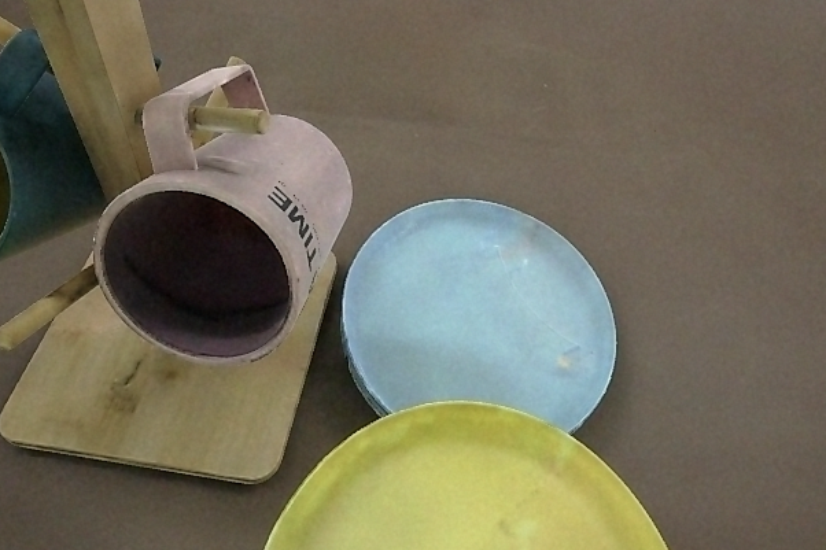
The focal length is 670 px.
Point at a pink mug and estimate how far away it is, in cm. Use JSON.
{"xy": [214, 270], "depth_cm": 32.6}
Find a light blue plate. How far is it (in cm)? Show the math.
Position in the image: (511, 312)
Edge pixels: (343, 297), (614, 326)
Apparent size = √((614 − 343)² + (326 − 297)²) = 273 px
Physical size ≈ 18.5 cm
Distance from the camera = focal length × physical size / apparent size = 670 × 18.5 / 273 = 45.4 cm
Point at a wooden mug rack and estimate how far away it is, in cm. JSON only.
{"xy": [104, 51], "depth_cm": 23.4}
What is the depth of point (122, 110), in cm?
25.5
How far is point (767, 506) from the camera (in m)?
0.425
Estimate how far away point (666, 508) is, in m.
0.415
